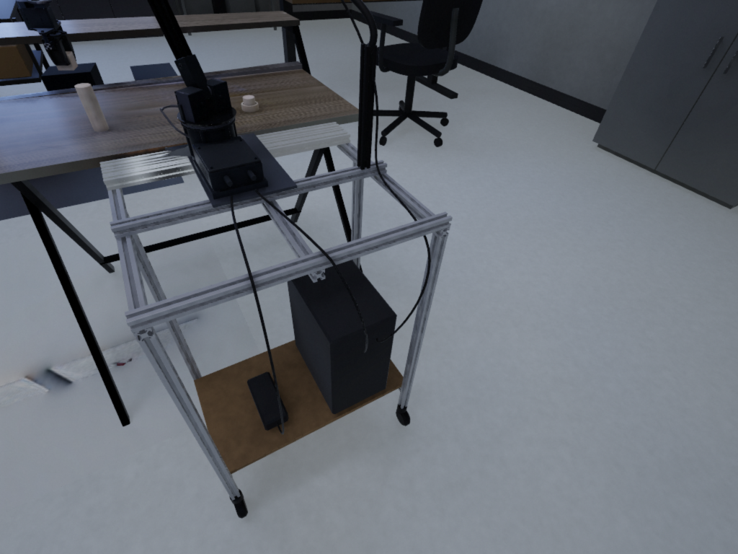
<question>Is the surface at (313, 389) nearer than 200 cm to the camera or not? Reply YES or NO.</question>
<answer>YES.</answer>
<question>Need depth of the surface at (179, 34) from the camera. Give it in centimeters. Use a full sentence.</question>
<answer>The range from the camera to the surface at (179, 34) is 63.2 cm.</answer>
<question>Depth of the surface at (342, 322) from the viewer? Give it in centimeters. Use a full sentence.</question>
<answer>The camera's distance to the surface at (342, 322) comes out to 80.0 cm.</answer>
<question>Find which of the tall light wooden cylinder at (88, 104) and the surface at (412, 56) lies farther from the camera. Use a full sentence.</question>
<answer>Of the tall light wooden cylinder at (88, 104) and the surface at (412, 56), the one farther from the camera is the surface at (412, 56).</answer>
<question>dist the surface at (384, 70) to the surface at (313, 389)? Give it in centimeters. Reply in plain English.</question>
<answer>Straight-line distance, the surface at (384, 70) to the surface at (313, 389): 197.3 cm.</answer>
